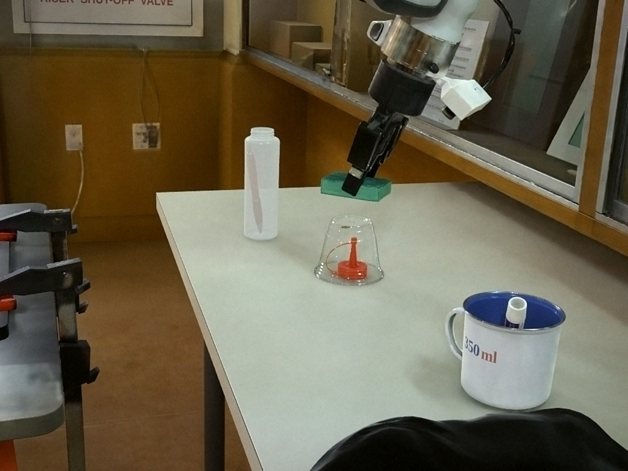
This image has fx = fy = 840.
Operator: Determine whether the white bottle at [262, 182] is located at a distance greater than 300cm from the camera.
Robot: No.
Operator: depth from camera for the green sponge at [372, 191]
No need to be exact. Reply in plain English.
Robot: About 108cm.
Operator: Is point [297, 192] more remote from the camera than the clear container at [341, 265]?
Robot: Yes.
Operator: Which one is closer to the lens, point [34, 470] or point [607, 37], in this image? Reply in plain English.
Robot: The nearer one is point [607, 37].
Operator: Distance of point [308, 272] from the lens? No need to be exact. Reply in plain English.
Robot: The depth is 115cm.
